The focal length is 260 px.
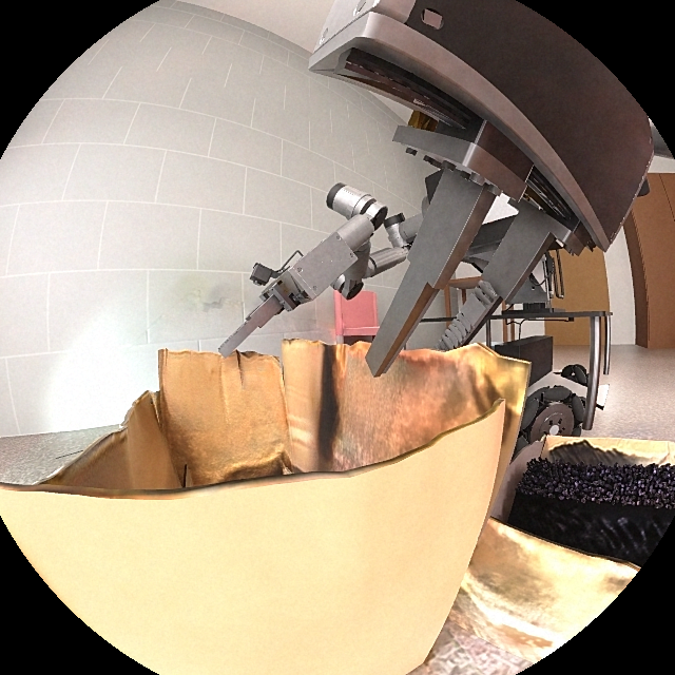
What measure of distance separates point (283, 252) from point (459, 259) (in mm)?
1350

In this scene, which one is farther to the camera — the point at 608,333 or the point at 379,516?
the point at 608,333

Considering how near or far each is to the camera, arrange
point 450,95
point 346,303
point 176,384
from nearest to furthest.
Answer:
point 450,95, point 176,384, point 346,303

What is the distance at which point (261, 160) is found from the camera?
3.896ft

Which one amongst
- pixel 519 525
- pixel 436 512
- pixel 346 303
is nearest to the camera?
pixel 436 512

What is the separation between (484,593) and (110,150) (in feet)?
5.28

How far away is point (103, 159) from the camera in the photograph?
61.5 centimetres

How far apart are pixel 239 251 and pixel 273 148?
718 mm

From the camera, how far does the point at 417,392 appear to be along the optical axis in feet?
0.42

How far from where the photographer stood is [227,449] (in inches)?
11.97

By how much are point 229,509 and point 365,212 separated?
43.3cm

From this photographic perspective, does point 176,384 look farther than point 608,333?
No

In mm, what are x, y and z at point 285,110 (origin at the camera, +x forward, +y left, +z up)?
(1269, 348, 1516)

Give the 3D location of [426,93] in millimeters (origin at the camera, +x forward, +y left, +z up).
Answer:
(35, -18, 50)

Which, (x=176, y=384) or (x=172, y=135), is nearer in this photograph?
(x=176, y=384)

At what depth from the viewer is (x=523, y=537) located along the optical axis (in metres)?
0.11

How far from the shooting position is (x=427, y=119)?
6.0 cm

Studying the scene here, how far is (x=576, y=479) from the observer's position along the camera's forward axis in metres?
0.14

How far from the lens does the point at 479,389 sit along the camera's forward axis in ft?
0.31

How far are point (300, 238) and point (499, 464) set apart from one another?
1.47 metres

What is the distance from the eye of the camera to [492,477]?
3.23 inches

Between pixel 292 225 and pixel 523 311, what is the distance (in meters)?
1.21

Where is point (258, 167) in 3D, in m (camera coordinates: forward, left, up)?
(1.182, 0.428, 0.929)
